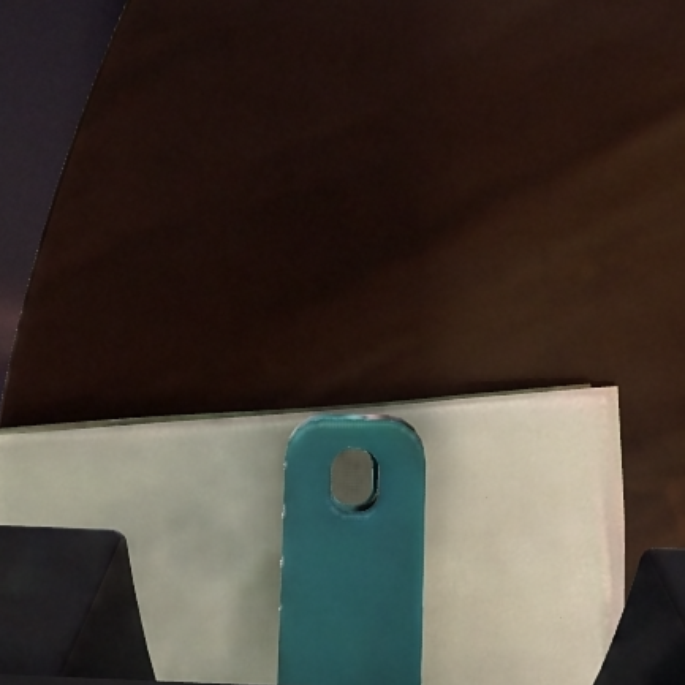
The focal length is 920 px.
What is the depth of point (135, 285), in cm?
17.3
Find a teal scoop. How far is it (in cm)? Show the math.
Pixel: (348, 638)
Edge pixels: (281, 550), (423, 553)
Span in the image = √((423 − 281)² + (553 − 550)²) = 142 px
Actual span ≈ 2.2 cm
Distance from the camera = focal length × actual span / span in the image = 920 × 2.2 / 142 = 14.3 cm
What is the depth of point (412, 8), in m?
0.164
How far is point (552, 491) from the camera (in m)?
0.177
